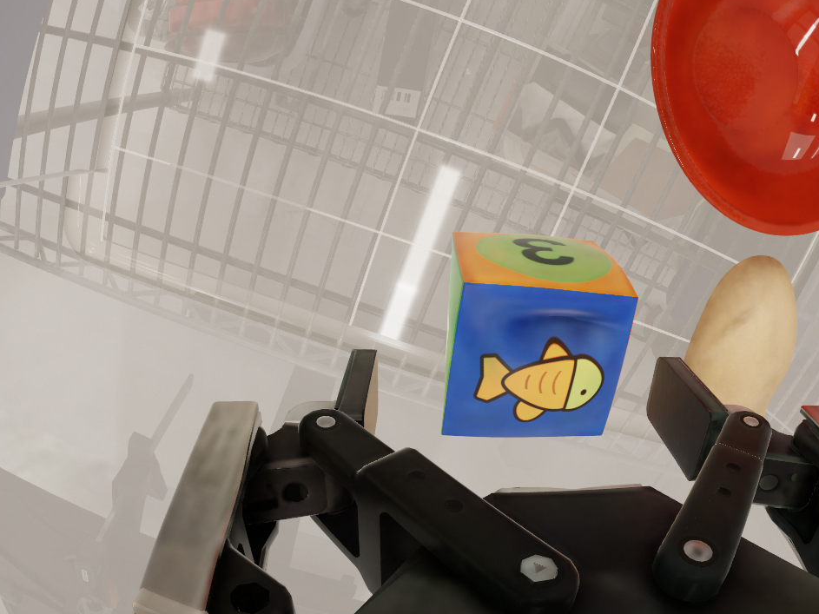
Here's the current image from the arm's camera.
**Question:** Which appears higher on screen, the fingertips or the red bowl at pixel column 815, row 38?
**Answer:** the red bowl at pixel column 815, row 38

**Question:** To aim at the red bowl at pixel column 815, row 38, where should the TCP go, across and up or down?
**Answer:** 18.6 centimetres right, 14.1 centimetres up

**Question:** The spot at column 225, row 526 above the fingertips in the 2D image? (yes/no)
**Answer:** no

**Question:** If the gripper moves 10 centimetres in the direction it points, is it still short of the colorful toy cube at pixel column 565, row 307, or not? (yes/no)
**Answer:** no

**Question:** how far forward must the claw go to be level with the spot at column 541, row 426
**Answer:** ~5.1 centimetres

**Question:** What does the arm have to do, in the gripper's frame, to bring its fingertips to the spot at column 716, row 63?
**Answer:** 12.4 centimetres right, 11.5 centimetres up, 11.1 centimetres forward

